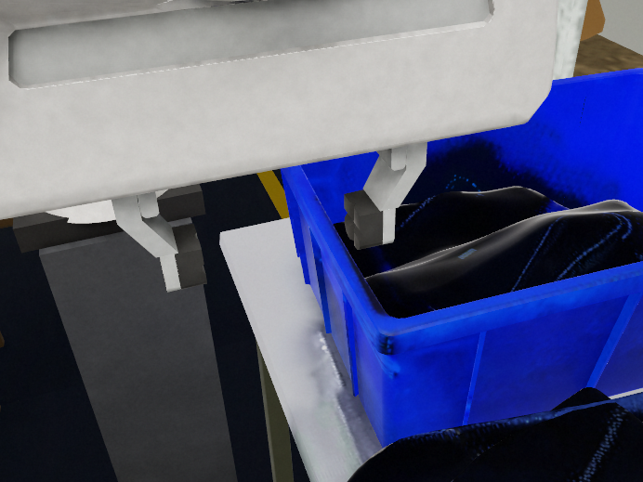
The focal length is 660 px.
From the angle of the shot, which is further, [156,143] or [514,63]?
[514,63]

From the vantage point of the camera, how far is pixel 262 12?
18.8 centimetres

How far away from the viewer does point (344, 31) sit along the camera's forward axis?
0.199 metres

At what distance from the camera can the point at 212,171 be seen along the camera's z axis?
0.680 ft

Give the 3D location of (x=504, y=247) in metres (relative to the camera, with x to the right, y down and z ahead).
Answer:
(0.190, 0.007, 0.687)

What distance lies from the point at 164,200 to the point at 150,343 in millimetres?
169

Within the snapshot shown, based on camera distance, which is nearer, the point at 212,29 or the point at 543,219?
the point at 212,29

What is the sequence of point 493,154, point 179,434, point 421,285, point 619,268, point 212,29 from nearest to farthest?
point 212,29, point 619,268, point 421,285, point 179,434, point 493,154

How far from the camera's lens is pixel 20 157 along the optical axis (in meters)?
0.186

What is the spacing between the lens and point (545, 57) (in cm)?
22.3

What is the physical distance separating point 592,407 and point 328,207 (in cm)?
41.5

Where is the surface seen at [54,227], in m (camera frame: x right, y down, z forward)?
(-0.243, -0.013, 0.607)

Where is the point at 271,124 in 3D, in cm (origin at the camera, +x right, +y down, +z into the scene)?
(-1.5, -3.6, 20.5)

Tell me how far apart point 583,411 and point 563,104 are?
45.0 centimetres

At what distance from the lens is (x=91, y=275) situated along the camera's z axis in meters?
0.637

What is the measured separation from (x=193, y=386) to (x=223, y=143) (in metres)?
0.606

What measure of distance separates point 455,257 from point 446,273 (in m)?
0.051

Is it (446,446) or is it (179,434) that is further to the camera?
(179,434)

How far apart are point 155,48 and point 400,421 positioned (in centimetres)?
51.2

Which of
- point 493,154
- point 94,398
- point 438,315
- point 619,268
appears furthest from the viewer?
point 493,154

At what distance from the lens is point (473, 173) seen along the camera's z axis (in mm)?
923

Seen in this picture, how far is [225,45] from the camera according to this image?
19.0 cm

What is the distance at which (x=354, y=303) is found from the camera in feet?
1.857
